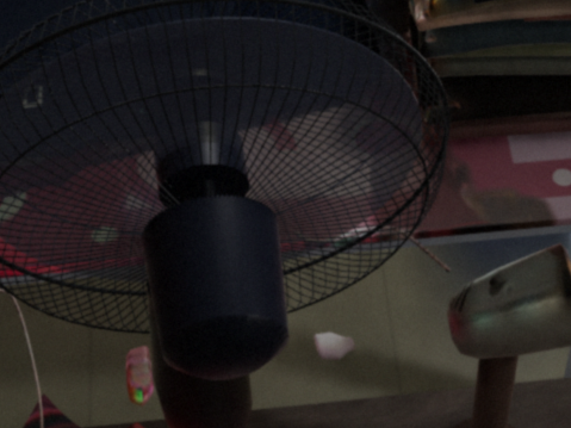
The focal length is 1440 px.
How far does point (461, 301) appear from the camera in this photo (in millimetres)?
1657

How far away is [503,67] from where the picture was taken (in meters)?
1.78

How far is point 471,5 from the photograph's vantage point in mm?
1640

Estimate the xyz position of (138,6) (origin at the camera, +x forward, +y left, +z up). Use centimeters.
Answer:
(115.6, 11.7, 16.6)

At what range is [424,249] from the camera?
5.866 feet

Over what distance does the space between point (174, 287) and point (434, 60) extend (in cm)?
66.2

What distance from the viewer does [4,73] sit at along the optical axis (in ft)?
6.18

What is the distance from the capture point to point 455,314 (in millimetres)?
1656

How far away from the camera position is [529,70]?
1.79m

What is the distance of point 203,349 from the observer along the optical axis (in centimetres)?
122.5

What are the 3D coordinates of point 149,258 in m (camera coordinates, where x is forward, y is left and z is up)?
(1.280, 0.119, -0.038)
